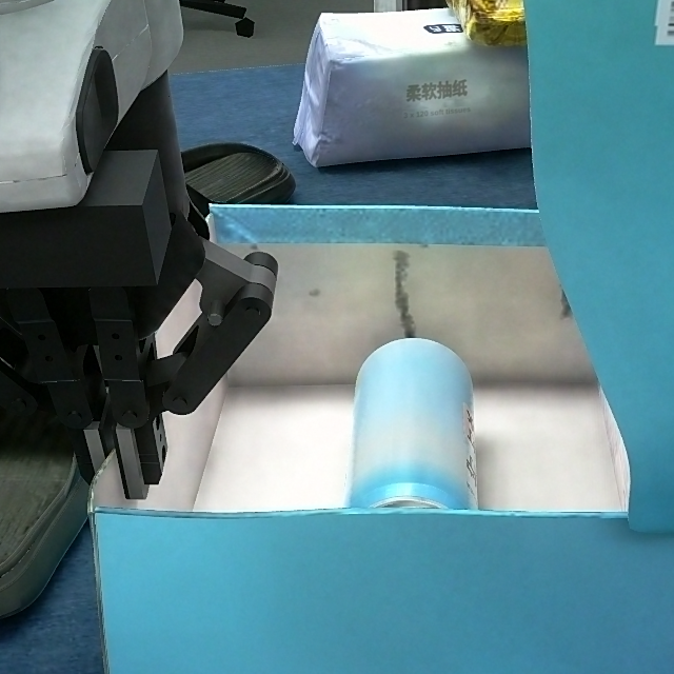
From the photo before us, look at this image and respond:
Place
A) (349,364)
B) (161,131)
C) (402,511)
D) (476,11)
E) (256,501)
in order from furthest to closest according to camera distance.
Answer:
1. (476,11)
2. (349,364)
3. (256,501)
4. (402,511)
5. (161,131)

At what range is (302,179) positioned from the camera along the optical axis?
1059 millimetres

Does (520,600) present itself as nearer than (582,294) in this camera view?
No

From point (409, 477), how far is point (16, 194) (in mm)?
266

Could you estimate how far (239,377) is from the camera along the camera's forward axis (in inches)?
29.93

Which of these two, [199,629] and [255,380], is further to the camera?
[255,380]

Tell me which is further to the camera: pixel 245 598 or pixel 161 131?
pixel 245 598

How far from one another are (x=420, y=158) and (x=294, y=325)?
381 mm

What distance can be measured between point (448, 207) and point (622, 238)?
300mm

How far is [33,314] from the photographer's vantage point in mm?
459

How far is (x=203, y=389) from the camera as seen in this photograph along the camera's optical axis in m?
0.485

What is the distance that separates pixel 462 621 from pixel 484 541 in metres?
0.031

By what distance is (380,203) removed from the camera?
1011 millimetres

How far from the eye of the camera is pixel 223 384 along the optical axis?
74.8 centimetres

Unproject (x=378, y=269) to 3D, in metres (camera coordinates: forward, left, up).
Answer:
(0.727, -0.021, 0.034)

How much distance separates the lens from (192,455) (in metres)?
0.658

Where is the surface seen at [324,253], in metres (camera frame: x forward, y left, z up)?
(0.724, 0.006, 0.041)

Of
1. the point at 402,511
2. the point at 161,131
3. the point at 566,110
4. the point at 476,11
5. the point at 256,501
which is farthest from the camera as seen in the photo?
the point at 476,11

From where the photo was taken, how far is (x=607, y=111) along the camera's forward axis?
1.297 ft

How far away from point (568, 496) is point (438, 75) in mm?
472

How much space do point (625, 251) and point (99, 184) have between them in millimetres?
149

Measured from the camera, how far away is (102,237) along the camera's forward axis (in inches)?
14.38

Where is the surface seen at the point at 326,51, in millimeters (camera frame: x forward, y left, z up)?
(1041, 7, 203)
